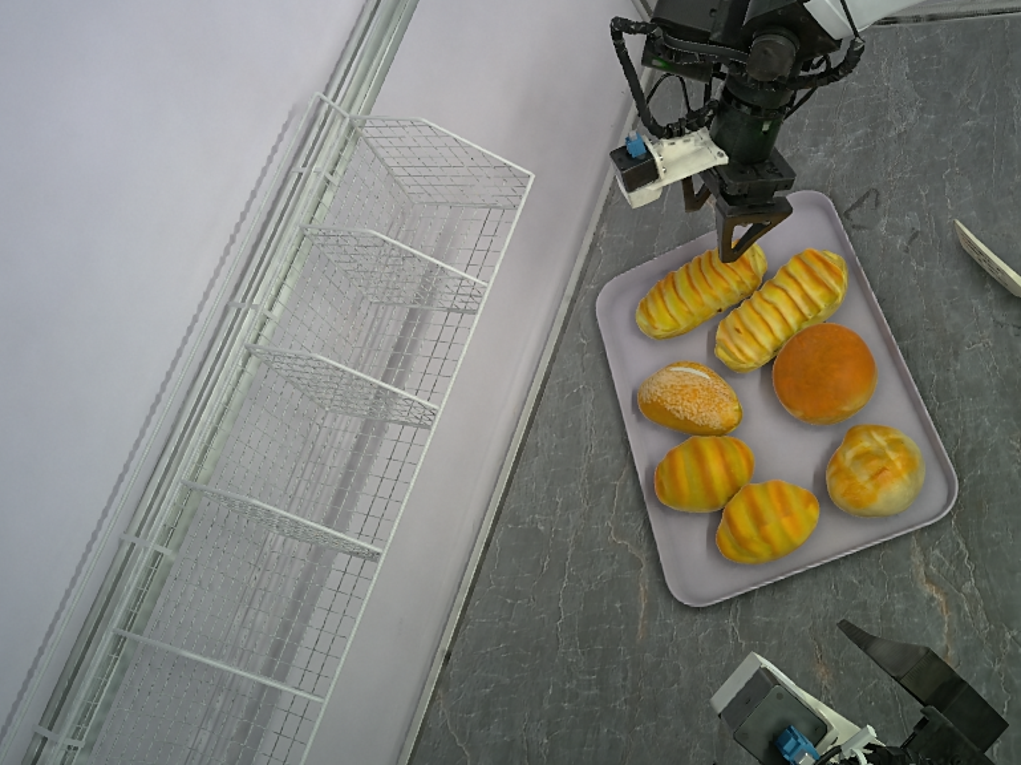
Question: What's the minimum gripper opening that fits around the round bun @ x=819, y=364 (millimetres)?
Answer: 92 millimetres

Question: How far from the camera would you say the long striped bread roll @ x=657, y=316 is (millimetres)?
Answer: 1101 millimetres

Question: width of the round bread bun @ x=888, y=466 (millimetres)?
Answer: 76 millimetres

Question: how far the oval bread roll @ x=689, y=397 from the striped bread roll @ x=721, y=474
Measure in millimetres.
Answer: 94 millimetres

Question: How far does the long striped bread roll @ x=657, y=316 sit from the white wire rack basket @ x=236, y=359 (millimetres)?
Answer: 446 millimetres

